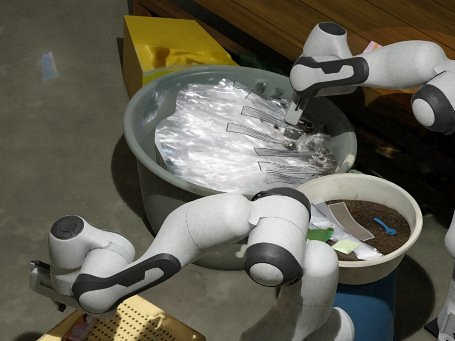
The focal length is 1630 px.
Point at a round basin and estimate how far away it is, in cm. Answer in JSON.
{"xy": [400, 202], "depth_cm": 372.2}
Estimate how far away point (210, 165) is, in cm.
399.5
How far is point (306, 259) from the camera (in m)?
3.193
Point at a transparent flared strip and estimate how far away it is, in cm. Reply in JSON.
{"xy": [267, 118], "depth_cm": 415.1}
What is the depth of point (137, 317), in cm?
366.0
